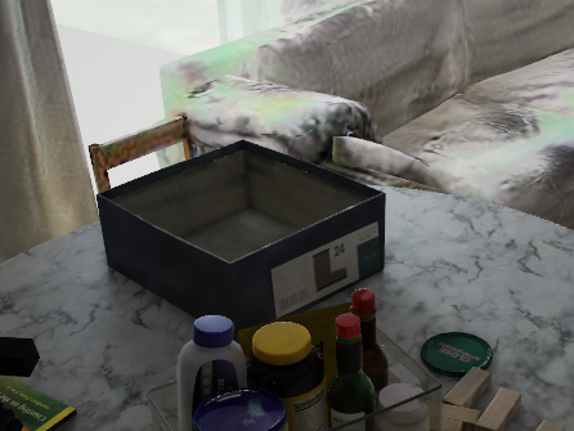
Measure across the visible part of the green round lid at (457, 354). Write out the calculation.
True span ≈ 8.8 cm
Opposite edges: (419, 354), (492, 354)
Span in the image = 492 - 419 = 73 px
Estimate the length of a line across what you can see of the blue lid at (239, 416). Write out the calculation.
True span ≈ 8.7 cm
Opposite edges: (193, 416), (287, 416)
Span in the image = 287 - 193 = 94 px
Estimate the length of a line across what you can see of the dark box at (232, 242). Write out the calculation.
True span ≈ 36.0 cm
Opposite edges: (133, 280), (376, 189)
Span in the image = sqrt((376 - 133)^2 + (280 - 189)^2) = 259 px
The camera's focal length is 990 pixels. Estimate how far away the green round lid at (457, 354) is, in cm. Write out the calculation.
Depth = focal length * true span / span in the image = 990 * 8.8 / 73 = 119.3 cm
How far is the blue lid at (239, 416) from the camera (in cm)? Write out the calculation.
Depth = focal length * true span / span in the image = 990 * 8.7 / 94 = 91.6 cm
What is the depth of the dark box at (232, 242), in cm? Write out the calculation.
Depth = focal length * true span / span in the image = 990 * 36.0 / 259 = 137.6 cm
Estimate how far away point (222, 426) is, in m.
0.885
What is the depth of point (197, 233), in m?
1.509
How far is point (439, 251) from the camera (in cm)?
142.9
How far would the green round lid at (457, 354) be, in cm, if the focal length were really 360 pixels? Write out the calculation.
Depth = focal length * true span / span in the image = 360 * 8.8 / 73 = 43.4 cm
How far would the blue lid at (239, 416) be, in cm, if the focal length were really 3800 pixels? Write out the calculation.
Depth = focal length * true span / span in the image = 3800 * 8.7 / 94 = 351.7 cm
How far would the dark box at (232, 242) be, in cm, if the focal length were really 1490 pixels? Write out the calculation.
Depth = focal length * true span / span in the image = 1490 * 36.0 / 259 = 207.1 cm
